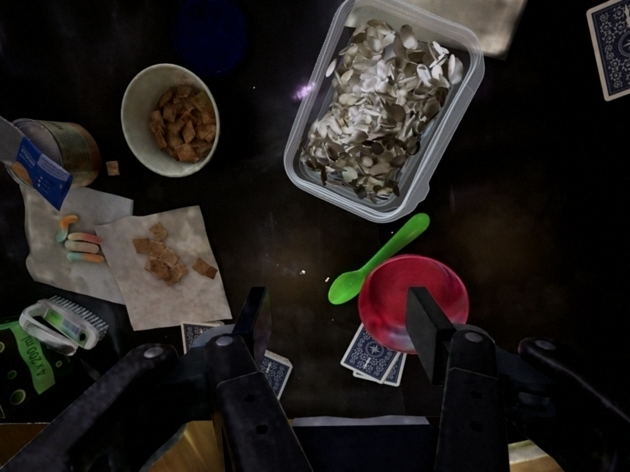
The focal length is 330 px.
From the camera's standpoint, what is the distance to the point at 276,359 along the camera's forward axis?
1.551ft

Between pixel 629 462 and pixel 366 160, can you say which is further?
pixel 366 160

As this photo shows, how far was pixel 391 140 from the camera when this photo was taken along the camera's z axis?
0.34 meters

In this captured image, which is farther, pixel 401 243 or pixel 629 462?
pixel 401 243

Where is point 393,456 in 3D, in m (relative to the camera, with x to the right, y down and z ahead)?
(0.016, 0.044, 0.066)

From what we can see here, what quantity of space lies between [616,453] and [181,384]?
4.10 inches

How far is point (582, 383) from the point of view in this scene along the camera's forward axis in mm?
80

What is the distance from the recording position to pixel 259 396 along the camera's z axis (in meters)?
0.07

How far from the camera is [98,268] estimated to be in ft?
1.62

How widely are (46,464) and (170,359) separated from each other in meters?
0.03

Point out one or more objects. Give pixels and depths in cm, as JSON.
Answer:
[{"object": "dark blue round lid", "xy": [205, 26], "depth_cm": 37.5}, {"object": "blue packet", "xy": [39, 172], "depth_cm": 38.9}, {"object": "serviette", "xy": [149, 302], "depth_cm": 48.9}]

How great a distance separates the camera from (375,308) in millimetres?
429

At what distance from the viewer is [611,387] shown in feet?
0.26

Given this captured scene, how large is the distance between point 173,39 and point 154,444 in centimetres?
42.6

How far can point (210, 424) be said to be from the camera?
1510 mm

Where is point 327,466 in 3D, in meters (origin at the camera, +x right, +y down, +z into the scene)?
(0.002, 0.044, 0.064)

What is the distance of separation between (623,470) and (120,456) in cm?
11.3

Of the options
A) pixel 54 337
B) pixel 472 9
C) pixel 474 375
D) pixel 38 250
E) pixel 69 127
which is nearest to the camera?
pixel 474 375
